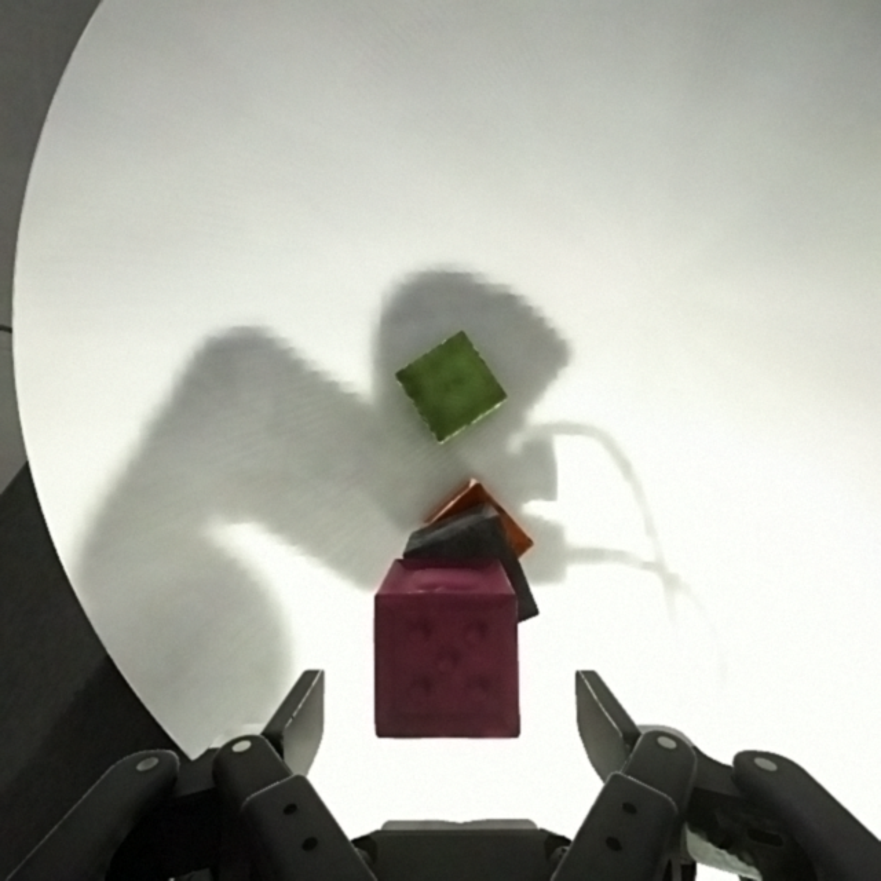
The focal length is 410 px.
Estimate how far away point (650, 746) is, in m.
0.095
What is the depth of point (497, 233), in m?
0.325
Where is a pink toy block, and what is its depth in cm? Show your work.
Pixel: (434, 691)
Endpoints: (373, 650), (518, 648)
Apparent size = √((518 - 373)² + (650 - 648)²) = 145 px
True size ≈ 5.4 cm
Depth = focal length · true size / apparent size = 410 · 5.4 / 145 = 15.3 cm
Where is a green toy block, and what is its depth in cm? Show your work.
Pixel: (459, 386)
Endpoints: (428, 352), (474, 422)
Apparent size = √((474 - 428)² + (422 - 352)²) = 84 px
True size ≈ 5.5 cm
Depth = focal length · true size / apparent size = 410 · 5.5 / 84 = 26.8 cm
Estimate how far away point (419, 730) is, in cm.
15.4
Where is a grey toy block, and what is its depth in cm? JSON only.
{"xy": [468, 536], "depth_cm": 20.9}
